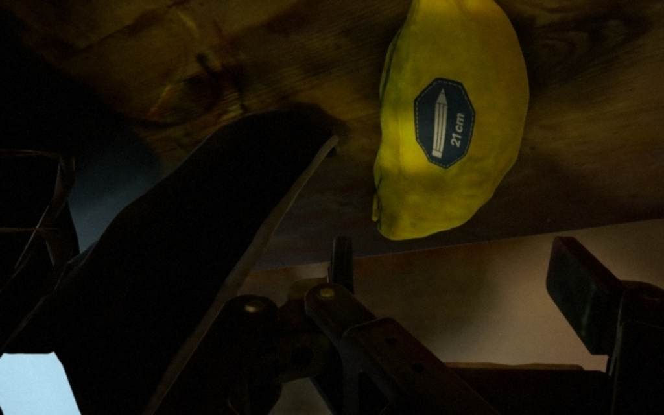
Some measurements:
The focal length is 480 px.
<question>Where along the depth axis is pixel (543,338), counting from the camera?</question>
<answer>15.3 inches</answer>
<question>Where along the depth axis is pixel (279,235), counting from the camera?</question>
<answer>18.3 inches</answer>
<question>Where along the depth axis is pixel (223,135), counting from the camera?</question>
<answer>9.1 inches</answer>
